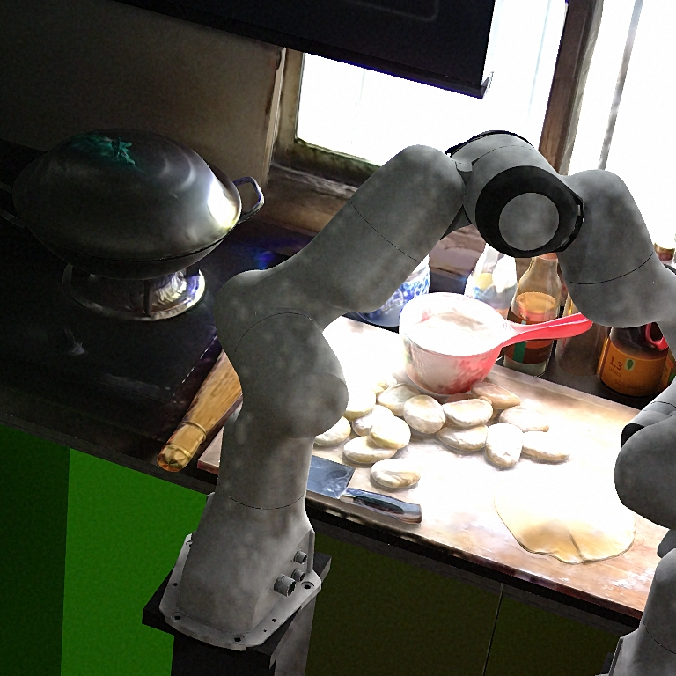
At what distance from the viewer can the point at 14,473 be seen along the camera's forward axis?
8.656 feet

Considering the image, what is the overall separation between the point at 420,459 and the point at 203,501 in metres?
0.32

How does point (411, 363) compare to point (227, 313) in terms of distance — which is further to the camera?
point (411, 363)

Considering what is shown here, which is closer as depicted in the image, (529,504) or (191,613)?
(191,613)

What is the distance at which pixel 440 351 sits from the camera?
2620 mm

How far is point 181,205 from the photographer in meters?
2.62

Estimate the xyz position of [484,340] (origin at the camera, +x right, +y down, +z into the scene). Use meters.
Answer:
(0.224, 0.003, 2.658)

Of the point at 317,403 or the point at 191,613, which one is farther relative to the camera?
the point at 191,613

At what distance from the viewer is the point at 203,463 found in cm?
240.7

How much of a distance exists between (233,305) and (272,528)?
11.06 inches

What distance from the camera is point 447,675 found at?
8.279 feet

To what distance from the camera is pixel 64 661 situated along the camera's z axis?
9.221 feet

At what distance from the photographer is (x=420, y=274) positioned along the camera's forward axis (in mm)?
2730

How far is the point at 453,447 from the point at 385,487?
146 millimetres

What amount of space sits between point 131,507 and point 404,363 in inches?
18.08

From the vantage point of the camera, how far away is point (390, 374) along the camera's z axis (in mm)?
2635

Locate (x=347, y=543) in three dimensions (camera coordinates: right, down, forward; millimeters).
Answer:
(13, 292, 2467)

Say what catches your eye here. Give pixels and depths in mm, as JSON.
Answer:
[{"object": "wok lid", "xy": [134, 218], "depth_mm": 2583}, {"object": "stove burner ring", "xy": [196, 289], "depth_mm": 2769}, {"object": "black wok", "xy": [147, 270], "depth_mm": 2600}, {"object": "whisk broom", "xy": [186, 434], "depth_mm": 2432}, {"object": "yellow dough sheet", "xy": [582, 531], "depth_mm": 2375}]
